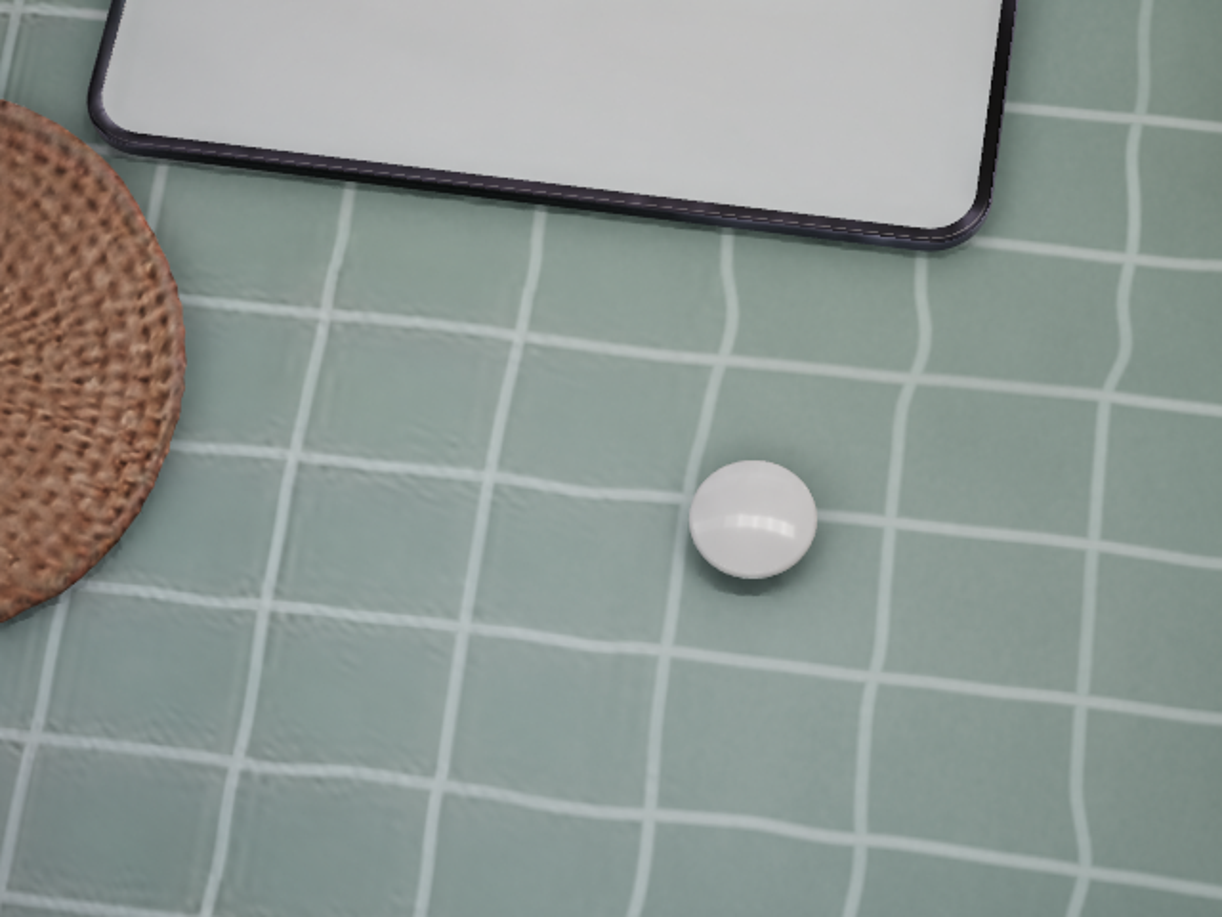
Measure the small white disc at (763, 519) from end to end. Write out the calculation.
Actual size: about 2.9 cm
Endpoints: (689, 519), (816, 519)
Size in the image = 816 - 689 = 127 px
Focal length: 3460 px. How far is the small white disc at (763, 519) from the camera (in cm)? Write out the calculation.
Distance = focal length * actual size / size in the image = 3460 * 2.9 / 127 = 79.0 cm
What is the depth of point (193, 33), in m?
0.865
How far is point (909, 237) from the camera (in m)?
0.832
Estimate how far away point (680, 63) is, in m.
0.856
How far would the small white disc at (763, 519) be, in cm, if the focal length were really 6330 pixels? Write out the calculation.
Distance = focal length * actual size / size in the image = 6330 * 2.9 / 127 = 144.5 cm
